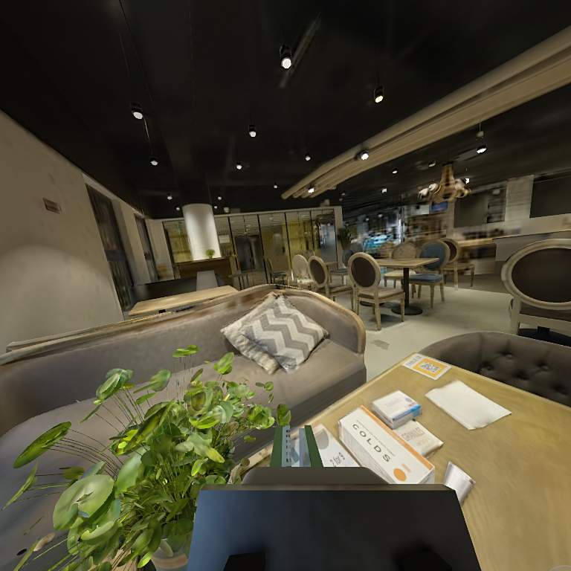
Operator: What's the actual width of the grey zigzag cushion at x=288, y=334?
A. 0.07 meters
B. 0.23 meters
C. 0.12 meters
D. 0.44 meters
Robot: D
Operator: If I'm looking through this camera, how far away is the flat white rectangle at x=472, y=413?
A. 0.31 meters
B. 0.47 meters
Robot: B
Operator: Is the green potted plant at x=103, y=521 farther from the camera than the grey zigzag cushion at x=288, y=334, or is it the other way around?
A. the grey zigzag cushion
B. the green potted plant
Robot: A
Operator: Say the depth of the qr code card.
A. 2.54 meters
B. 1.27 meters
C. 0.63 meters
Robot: C
